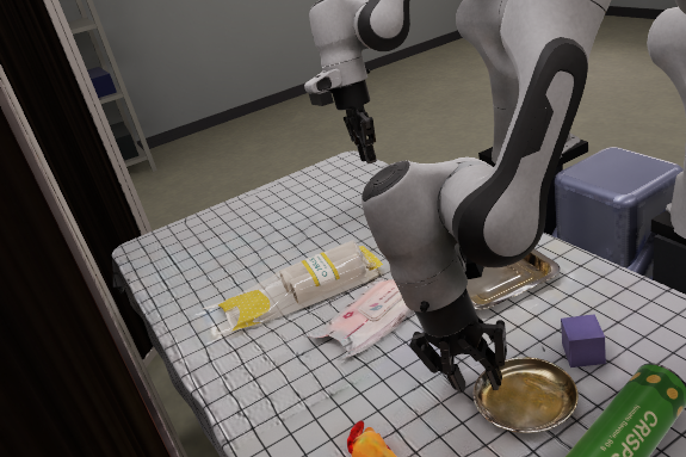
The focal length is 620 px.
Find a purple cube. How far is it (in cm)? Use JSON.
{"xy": [579, 353], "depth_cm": 88.9}
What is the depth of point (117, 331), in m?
0.675
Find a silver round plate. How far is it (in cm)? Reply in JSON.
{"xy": [523, 399], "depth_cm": 86.5}
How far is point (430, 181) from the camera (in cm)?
74.2
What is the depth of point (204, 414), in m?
0.974
